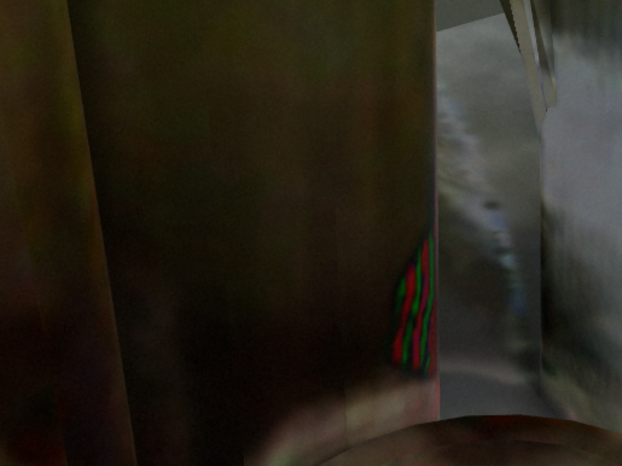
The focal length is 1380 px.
Question: Using depth, how far is point (255, 324) from point (40, 345)? Give it in cm. Leave out the unit.
Answer: 4

Question: Which is nearer to us in this shot, point (612, 180) or point (40, 345)?
Answer: point (40, 345)

Question: What's the camera depth reading for point (332, 368)? Give it in cm. Leave out the unit.
Answer: 22

Question: Depth reading at point (275, 221)? Give it in cm. Leave out the unit.
Answer: 20

